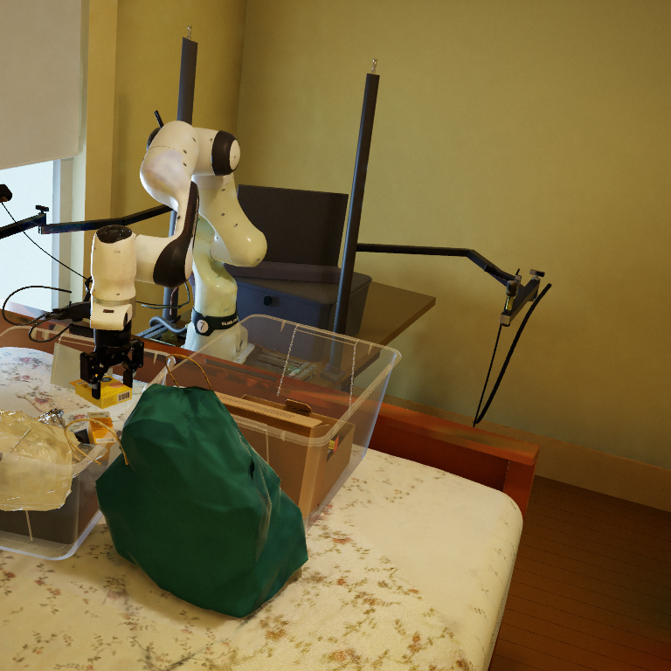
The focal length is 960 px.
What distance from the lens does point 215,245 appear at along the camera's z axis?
8.089ft

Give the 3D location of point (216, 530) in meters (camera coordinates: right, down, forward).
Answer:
(-0.201, 0.329, 1.619)

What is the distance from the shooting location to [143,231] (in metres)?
3.523

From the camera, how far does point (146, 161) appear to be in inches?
81.31

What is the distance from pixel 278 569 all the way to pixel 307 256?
1.367m

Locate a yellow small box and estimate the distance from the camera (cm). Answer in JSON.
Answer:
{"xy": [113, 387], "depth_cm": 201.0}

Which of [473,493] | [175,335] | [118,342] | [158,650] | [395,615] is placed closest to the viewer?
[158,650]

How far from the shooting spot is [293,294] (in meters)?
2.775

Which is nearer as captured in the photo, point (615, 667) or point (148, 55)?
point (615, 667)

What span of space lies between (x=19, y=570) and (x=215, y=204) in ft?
3.358

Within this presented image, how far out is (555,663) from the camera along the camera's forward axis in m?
2.843

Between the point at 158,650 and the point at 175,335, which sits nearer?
the point at 158,650

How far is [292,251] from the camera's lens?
2893mm

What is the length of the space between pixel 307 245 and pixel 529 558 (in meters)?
1.368

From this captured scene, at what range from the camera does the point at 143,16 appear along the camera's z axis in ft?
10.495

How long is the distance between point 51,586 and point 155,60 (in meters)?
2.134

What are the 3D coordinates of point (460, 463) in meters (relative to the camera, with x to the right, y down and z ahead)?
(0.304, 0.310, 2.329)

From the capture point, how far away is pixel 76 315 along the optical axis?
1.934 meters

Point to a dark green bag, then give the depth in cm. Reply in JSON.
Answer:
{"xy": [156, 495], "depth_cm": 167.7}
